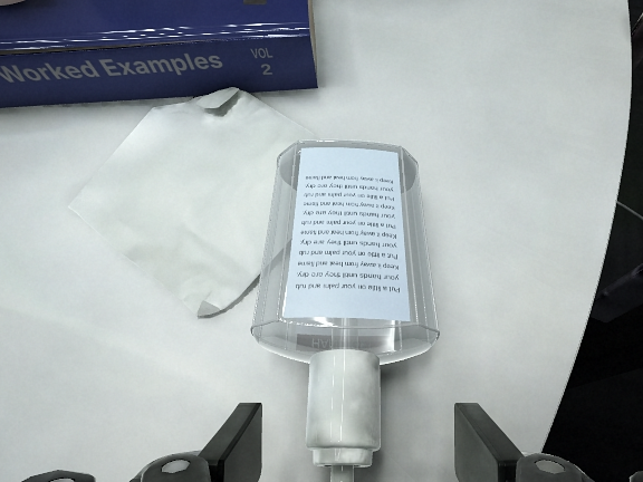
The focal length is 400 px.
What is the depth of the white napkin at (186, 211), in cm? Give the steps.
True span: about 12.3 cm
Edge pixels: (139, 267), (274, 110)
Span in the image = sqrt((274 - 139)^2 + (267 - 110)^2) = 207 px
Distance = focal length * true span / span in the image = 400 * 12.3 / 207 = 23.8 cm
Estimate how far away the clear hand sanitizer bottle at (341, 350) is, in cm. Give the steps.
True span: about 13.8 cm
Edge pixels: (323, 466), (374, 141)
Span in the image = sqrt((374 - 323)^2 + (466 - 141)^2) = 329 px
Distance = focal length * true span / span in the image = 400 * 13.8 / 329 = 16.8 cm
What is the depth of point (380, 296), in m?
0.15
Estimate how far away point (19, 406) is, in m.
0.18
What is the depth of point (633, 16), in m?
1.47
